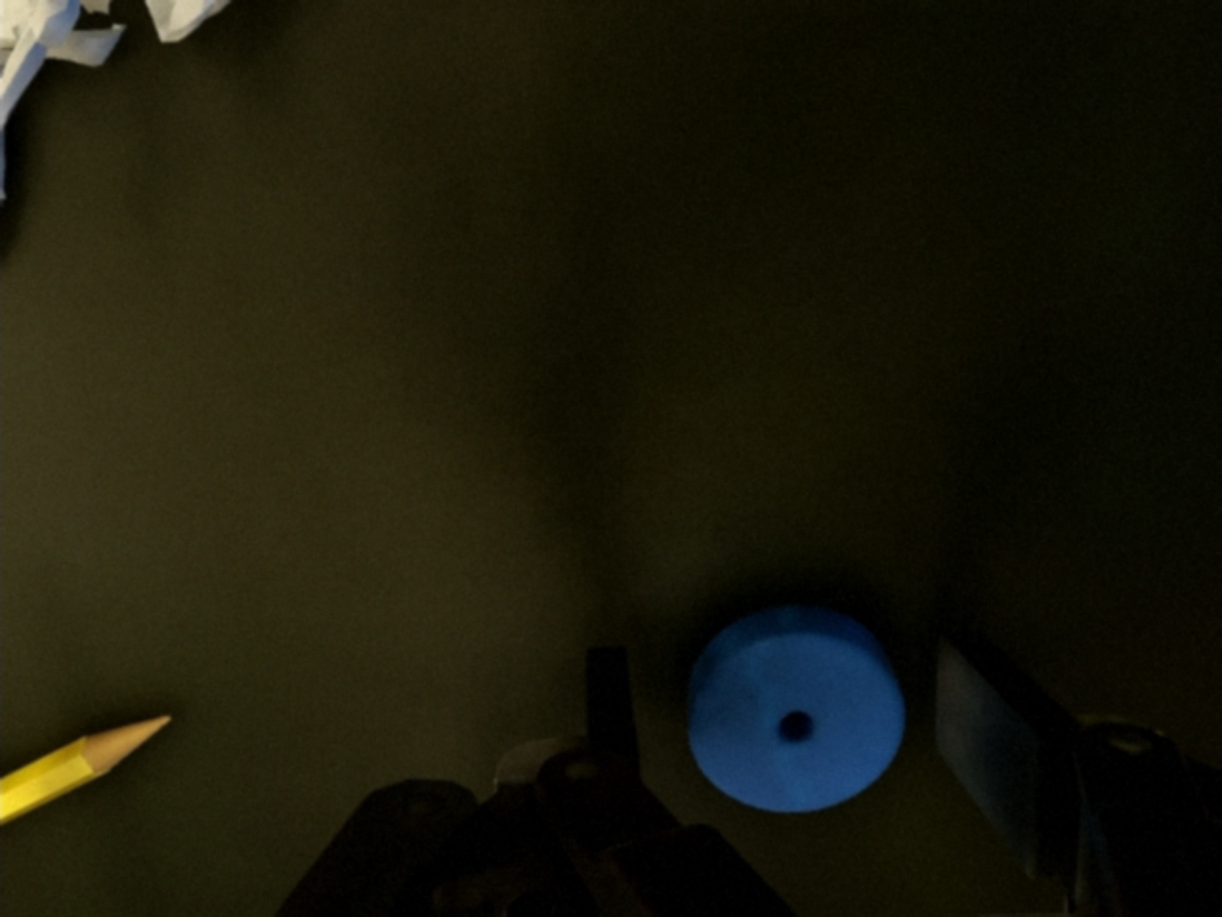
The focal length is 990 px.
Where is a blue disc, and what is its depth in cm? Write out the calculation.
Pixel: (816, 682)
Opposite edges: (687, 708), (904, 708)
Apparent span = 904 − 687 = 217 px
Real span ≈ 3.6 cm
Distance = focal length × real span / apparent span = 990 × 3.6 / 217 = 16.4 cm
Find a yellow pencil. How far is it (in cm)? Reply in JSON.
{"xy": [46, 770], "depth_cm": 17.3}
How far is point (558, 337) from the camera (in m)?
0.15
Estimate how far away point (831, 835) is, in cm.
19.0
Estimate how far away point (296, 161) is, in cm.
14.0
